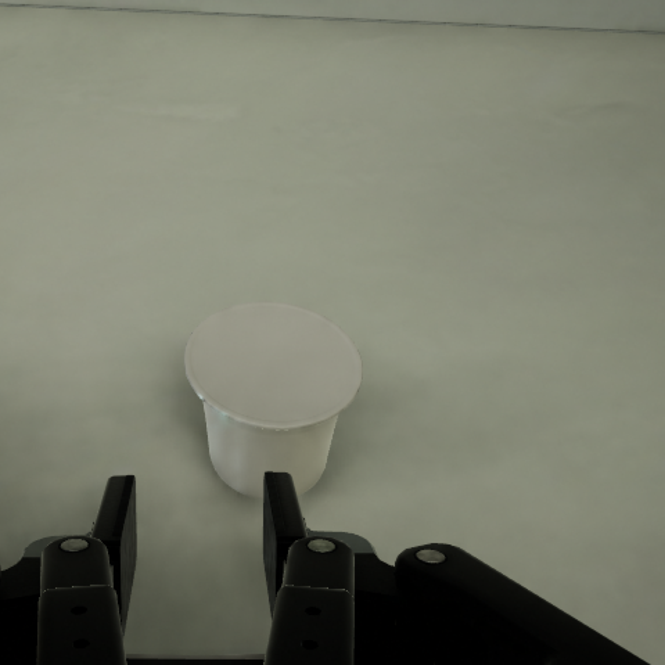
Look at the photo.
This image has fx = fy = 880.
For the gripper to line up with the white small cup near column 268, row 359, what vertical move in the end effector's frame is needed, in cm? Format: JSON Positive means up.
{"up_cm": 2.5}
How much more must the gripper move forward for its fingers to be level with the white small cup near column 268, row 359, in cm? Format: JSON
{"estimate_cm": 5.0}
Please check if the fingers are aligned to the surface at column 273, row 467 within 5 cm. Format: JSON
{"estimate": true}
Which of these is nearer to the robot's fingertips: the surface at column 441, row 504 or the surface at column 280, row 189? Format: JSON
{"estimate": "surface at column 441, row 504"}
